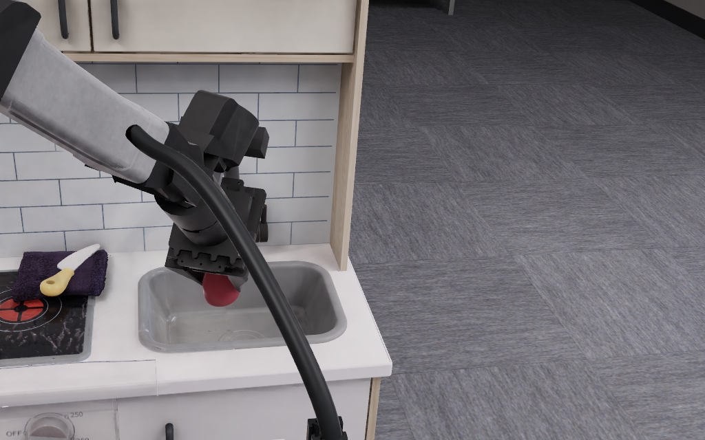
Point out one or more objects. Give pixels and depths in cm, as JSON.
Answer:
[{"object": "knife", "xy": [48, 285], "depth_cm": 100.3}]

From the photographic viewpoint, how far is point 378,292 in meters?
2.288

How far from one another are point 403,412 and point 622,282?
0.893 metres

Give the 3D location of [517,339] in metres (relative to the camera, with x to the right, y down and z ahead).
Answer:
(0.412, 0.299, 2.144)

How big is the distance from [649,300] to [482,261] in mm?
466

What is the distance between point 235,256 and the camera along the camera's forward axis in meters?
0.872

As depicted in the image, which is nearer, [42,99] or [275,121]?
[42,99]

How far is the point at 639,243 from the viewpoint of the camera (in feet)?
8.674

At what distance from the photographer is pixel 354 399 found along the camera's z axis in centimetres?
99.5

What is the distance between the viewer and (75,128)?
0.621m

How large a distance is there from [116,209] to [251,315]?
225 millimetres

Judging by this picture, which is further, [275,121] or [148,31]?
[275,121]

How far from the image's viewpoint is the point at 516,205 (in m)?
2.820

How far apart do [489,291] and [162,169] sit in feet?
5.662

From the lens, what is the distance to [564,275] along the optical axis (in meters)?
2.440

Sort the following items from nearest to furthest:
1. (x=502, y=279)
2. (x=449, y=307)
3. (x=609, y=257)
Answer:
(x=449, y=307) < (x=502, y=279) < (x=609, y=257)

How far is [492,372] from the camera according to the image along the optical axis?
6.619 feet

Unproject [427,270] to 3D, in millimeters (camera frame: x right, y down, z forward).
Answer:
(210, 142, 2408)
